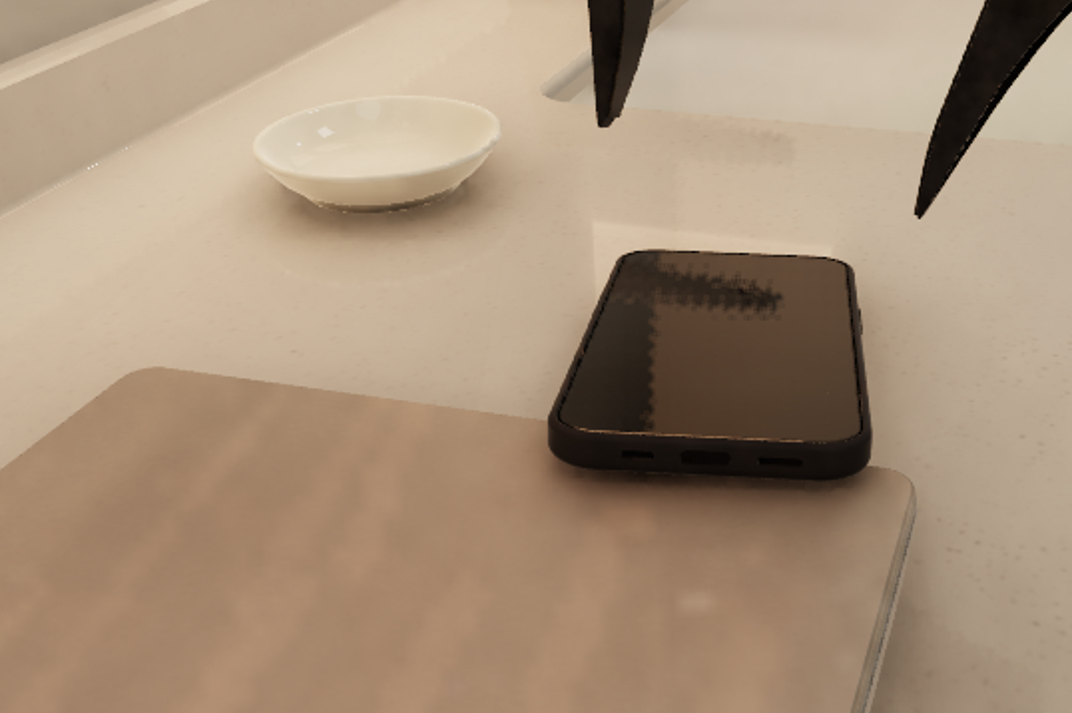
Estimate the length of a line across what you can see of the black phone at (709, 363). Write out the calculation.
Physical span ≈ 8.0 cm
Edges: (574, 358), (864, 370)
Span in pixels = √((864 − 574)² + (370 − 358)²) = 290 px
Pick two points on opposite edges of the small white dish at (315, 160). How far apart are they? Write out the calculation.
Physical span ≈ 9.3 cm
Edges: (253, 154), (487, 154)
Span in pixels = 487 − 253 = 234 px
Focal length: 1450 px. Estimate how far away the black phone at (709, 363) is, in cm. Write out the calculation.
Depth = focal length × physical span ÷ span in pixels = 1450 × 8.0 ÷ 290 = 40.0 cm
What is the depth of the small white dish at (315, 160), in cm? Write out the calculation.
Depth = focal length × physical span ÷ span in pixels = 1450 × 9.3 ÷ 234 = 57.6 cm
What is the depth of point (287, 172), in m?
0.557
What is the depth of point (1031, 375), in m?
0.450
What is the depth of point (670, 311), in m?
0.442
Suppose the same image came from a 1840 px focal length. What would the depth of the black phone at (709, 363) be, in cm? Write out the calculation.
Depth = focal length × physical span ÷ span in pixels = 1840 × 8.0 ÷ 290 = 50.8 cm
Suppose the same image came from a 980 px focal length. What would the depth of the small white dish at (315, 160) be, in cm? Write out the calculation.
Depth = focal length × physical span ÷ span in pixels = 980 × 9.3 ÷ 234 = 38.9 cm
